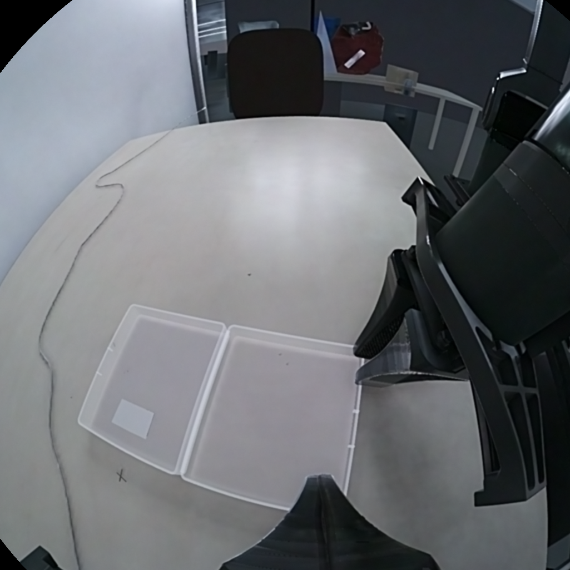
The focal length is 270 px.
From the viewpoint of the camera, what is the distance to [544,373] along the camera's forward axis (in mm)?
328

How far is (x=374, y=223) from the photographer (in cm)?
27.1

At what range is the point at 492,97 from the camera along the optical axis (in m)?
0.17

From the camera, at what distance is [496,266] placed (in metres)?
0.06

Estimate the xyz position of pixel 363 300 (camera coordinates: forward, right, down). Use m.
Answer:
(0.207, 0.063, 0.012)

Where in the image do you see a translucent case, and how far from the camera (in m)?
[305, 400], 0.157 m

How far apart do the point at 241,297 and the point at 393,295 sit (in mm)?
133

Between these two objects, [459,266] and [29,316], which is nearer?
[459,266]

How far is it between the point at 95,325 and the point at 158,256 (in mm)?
95

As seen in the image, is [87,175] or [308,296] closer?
[308,296]

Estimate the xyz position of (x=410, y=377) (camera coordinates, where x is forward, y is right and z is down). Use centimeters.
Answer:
(12.8, 6.8, 5.0)

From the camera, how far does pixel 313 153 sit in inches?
15.79

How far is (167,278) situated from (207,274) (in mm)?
41

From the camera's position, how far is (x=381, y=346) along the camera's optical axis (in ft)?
0.47

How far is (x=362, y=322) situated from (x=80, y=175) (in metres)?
0.65

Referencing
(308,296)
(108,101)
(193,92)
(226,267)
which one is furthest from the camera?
(193,92)

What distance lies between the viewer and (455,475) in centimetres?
11.3

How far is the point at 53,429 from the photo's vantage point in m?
0.14
